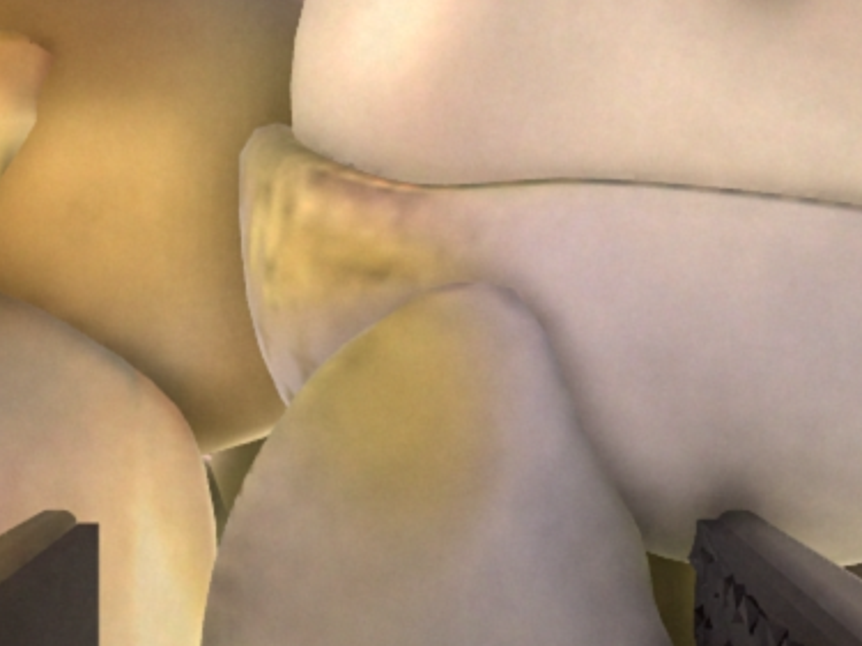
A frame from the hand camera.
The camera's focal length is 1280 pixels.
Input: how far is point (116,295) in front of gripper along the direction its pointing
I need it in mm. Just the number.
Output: 43
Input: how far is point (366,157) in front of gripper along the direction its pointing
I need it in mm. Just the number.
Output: 20
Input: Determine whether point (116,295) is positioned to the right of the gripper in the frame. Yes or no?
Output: No
